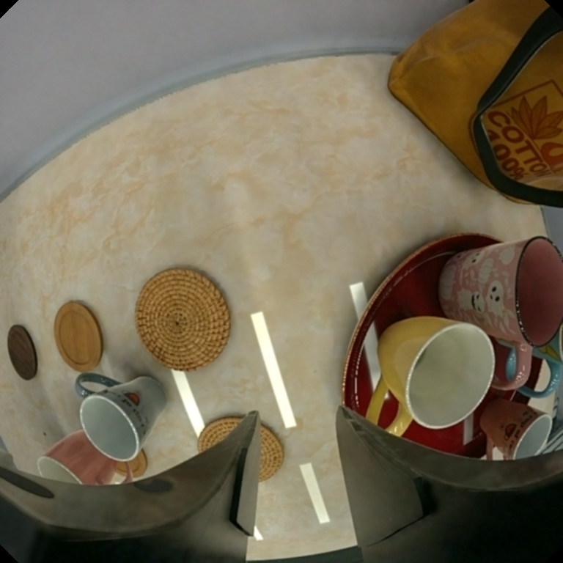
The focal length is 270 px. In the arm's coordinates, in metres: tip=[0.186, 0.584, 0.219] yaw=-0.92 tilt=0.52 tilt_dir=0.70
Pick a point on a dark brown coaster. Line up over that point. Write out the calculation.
Dark brown coaster: at (28, 352)
Where the gripper would land: (292, 333)
Error right in the picture ≈ -0.398 m
Error up in the picture ≈ -0.059 m
Picture right, in the arm's axes = (cos(yaw), sin(yaw)) = (cos(-0.92), sin(-0.92)) = (0.606, -0.796)
Picture up, in the arm's axes = (-sin(yaw), cos(yaw)) = (0.796, 0.606)
Move = error right × picture right + error up × picture up = -0.398 × (0.606, -0.796) + (-0.059) × (0.796, 0.606) = (-0.288, 0.281) m
Target = tip + move = (0.186, 0.584) + (-0.288, 0.281) = (-0.102, 0.865) m
Length of the move = √((-0.288)² + 0.281²) = 0.402 m
Lined up before the move (within 0.02 m)? 0.402 ≥ 0.02, so no
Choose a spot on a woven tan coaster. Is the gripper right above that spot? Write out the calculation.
Woven tan coaster: at (166, 305)
Where the gripper would land: (292, 333)
Error right in the picture ≈ -0.131 m
Error up in the picture ≈ 0.027 m
Picture right, in the arm's axes = (cos(yaw), sin(yaw)) = (cos(-0.92), sin(-0.92)) = (0.606, -0.796)
Picture up, in the arm's axes = (-sin(yaw), cos(yaw)) = (0.796, 0.606)
Move = error right × picture right + error up × picture up = -0.131 × (0.606, -0.796) + 0.027 × (0.796, 0.606) = (-0.058, 0.121) m
Target = tip + move = (0.186, 0.584) + (-0.058, 0.121) = (0.128, 0.705) m
Length of the move = √((-0.058)² + 0.121²) = 0.134 m
Lined up (within 0.02 m)? 0.134 ≥ 0.02, so no
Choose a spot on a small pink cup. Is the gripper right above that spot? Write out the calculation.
Small pink cup: at (534, 427)
Where the gripper would land: (292, 333)
Error right in the picture ≈ 0.307 m
Error up in the picture ≈ -0.128 m
Picture right, in the arm's axes = (cos(yaw), sin(yaw)) = (cos(-0.92), sin(-0.92)) = (0.606, -0.796)
Picture up, in the arm's axes = (-sin(yaw), cos(yaw)) = (0.796, 0.606)
Move = error right × picture right + error up × picture up = 0.307 × (0.606, -0.796) + (-0.128) × (0.796, 0.606) = (0.084, -0.322) m
Target = tip + move = (0.186, 0.584) + (0.084, -0.322) = (0.270, 0.262) m
Length of the move = √(0.084² + (-0.322)²) = 0.333 m
Lined up (within 0.02 m)? 0.333 ≥ 0.02, so no
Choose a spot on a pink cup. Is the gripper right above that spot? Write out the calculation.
Pink cup: at (506, 287)
Where the gripper would land: (292, 333)
Error right in the picture ≈ 0.155 m
Error up in the picture ≈ 0.049 m
Picture right, in the arm's axes = (cos(yaw), sin(yaw)) = (cos(-0.92), sin(-0.92)) = (0.606, -0.796)
Picture up, in the arm's axes = (-sin(yaw), cos(yaw)) = (0.796, 0.606)
Move = error right × picture right + error up × picture up = 0.155 × (0.606, -0.796) + 0.049 × (0.796, 0.606) = (0.133, -0.094) m
Target = tip + move = (0.186, 0.584) + (0.133, -0.094) = (0.319, 0.490) m
Length of the move = √(0.133² + (-0.094)²) = 0.163 m
Lined up (within 0.02 m)? 0.163 ≥ 0.02, so no
